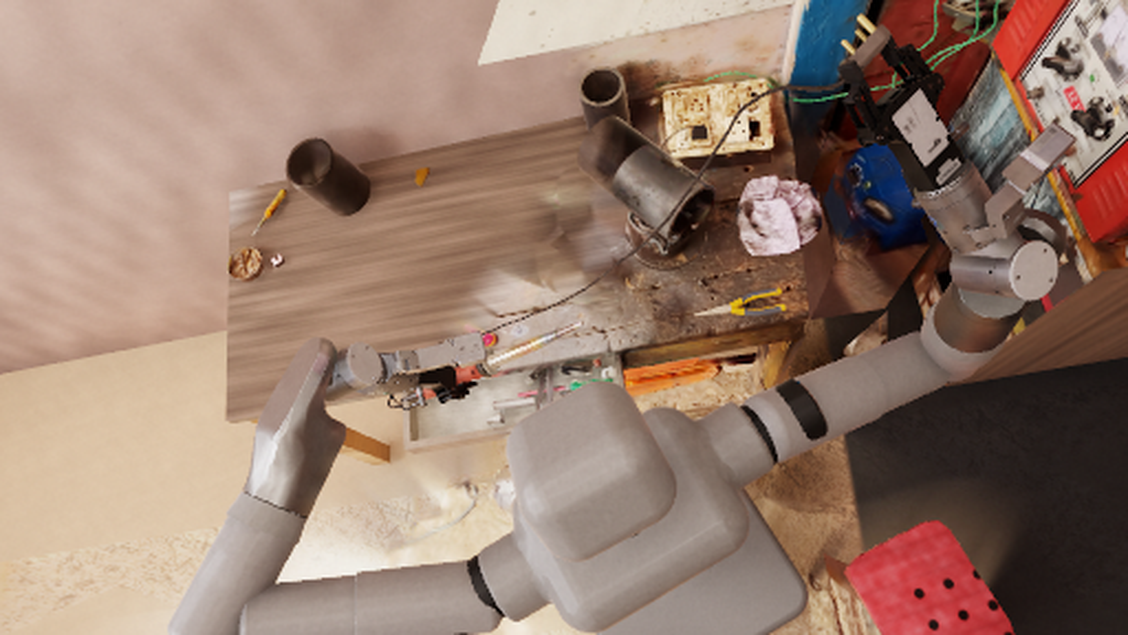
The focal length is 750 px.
**Not the length, the width: how wide is the dark open cylinder @ (313, 175) (meters)?**
0.11 metres.

**Measure the width of the pale pink rag @ (778, 201) from the image. (in meters)**
0.15 metres.

**Estimate how far the plug @ (877, 40) lies from the cylindrical machine housing @ (635, 155) in the physical scene. (in meters)**
0.62 metres.

**The dark open cylinder @ (313, 175) and the pale pink rag @ (778, 201): distance (meters)?**
0.95 metres.

**What's your best estimate of how long the dark open cylinder @ (313, 175) is (meters)?**
0.18 metres.

